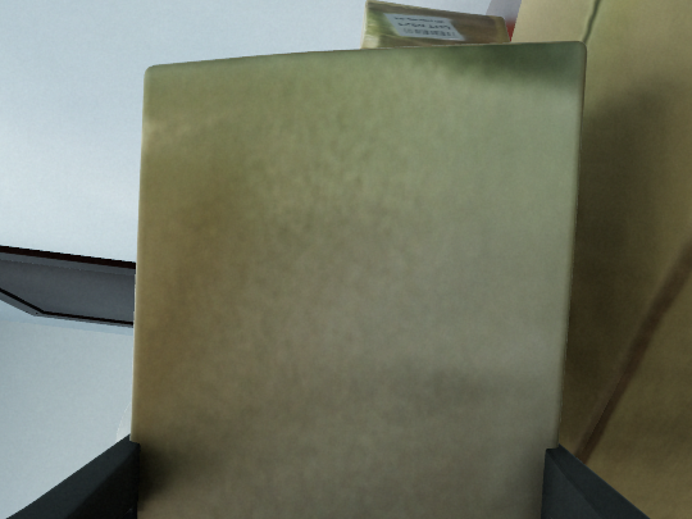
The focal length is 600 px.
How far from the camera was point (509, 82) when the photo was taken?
0.323ft

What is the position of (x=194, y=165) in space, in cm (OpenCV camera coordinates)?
(-2.6, -1.6, 10.1)

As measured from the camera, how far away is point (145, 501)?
0.104 metres

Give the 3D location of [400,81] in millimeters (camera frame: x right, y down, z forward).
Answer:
(9, -29, 99)

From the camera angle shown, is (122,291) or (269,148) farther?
(122,291)

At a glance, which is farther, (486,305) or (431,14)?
(431,14)

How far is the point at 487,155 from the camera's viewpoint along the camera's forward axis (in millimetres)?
99

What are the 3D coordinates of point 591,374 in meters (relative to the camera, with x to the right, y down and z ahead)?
(0.059, 0.028, 0.144)

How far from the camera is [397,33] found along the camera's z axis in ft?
1.440

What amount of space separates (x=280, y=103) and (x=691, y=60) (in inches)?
3.05

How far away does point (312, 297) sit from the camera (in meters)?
0.102

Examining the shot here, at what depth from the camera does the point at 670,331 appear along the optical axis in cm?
12.1

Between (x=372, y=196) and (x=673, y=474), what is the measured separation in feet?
0.369

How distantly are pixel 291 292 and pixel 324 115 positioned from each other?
0.030 metres

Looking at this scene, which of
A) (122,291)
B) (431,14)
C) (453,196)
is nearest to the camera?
(453,196)

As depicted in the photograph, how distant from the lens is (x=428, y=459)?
0.340 feet

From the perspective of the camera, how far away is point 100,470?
93 mm

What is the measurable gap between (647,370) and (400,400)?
0.061m

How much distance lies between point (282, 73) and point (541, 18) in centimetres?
13.8

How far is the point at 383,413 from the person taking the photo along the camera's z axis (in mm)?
103

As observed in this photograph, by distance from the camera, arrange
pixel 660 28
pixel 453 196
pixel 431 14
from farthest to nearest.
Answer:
pixel 431 14, pixel 660 28, pixel 453 196

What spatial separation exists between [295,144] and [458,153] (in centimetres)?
2.7

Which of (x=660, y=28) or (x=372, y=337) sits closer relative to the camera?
(x=372, y=337)
